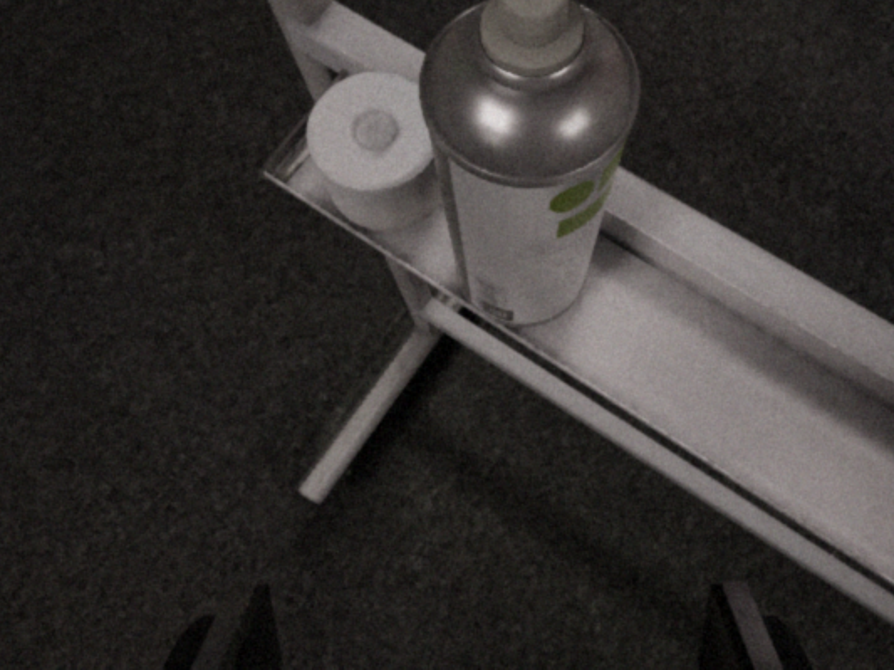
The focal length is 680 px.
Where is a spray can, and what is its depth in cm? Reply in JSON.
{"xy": [502, 141], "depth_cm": 18.8}
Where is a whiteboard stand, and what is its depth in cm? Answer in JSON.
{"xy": [795, 355], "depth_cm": 32.7}
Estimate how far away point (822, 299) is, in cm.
31.3
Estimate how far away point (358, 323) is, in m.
1.02
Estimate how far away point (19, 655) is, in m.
0.90
